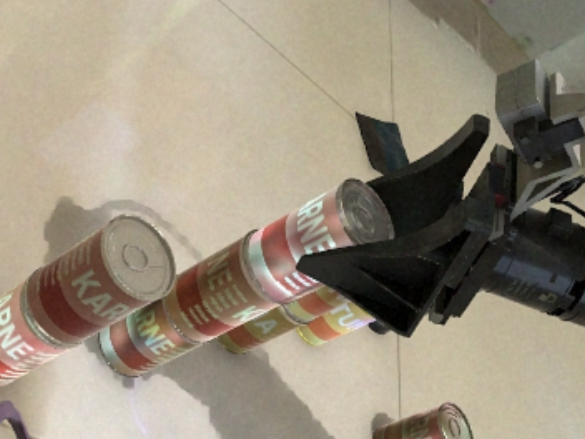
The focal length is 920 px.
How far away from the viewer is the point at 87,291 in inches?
20.35

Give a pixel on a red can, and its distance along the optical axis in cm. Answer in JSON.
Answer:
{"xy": [341, 217], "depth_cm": 55.3}

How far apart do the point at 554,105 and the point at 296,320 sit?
32.5 cm

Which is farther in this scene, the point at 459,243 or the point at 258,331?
the point at 258,331

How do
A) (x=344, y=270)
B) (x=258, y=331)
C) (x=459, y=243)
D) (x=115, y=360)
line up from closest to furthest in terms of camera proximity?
(x=459, y=243)
(x=344, y=270)
(x=115, y=360)
(x=258, y=331)

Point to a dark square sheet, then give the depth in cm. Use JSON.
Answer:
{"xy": [389, 145], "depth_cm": 119.4}

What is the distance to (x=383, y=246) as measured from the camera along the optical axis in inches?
21.27

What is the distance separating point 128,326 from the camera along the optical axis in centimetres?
66.7

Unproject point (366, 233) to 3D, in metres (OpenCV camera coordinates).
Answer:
(0.045, 0.009, 0.567)

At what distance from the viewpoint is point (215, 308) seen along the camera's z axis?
617 mm

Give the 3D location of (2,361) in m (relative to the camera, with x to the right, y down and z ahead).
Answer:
(-0.184, 0.090, 0.571)

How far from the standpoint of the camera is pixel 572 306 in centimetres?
55.5

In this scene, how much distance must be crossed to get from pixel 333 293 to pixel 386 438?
23.1cm

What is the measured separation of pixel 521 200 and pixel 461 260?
1.80 inches

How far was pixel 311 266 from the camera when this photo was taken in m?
0.566

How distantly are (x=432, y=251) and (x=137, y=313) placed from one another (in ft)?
0.795

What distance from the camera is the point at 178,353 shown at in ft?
2.184

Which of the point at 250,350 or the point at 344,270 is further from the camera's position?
the point at 250,350

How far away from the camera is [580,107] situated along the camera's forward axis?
1.570 feet
